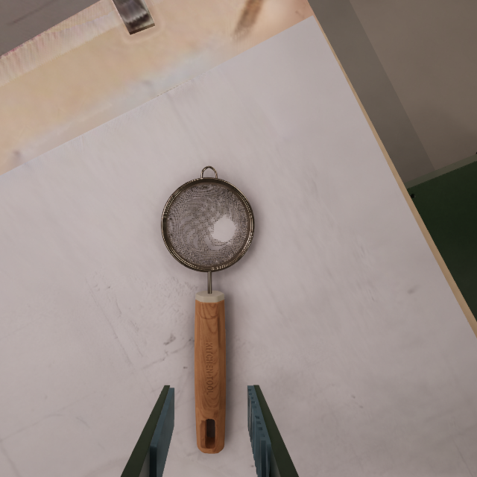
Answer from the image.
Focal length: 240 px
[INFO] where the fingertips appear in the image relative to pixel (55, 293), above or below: below
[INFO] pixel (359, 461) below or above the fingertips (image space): below
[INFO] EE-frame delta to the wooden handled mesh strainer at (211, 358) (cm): left 0.1; up 1.7; forward 2.5
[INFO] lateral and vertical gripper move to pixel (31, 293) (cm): left 14.6; up 6.1
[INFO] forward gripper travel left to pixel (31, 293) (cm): 4.5
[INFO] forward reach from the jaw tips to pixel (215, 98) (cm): 2.8
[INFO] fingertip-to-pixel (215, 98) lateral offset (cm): right 0.3
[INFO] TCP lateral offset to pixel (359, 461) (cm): right 11.5
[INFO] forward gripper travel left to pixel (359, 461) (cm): 4.7
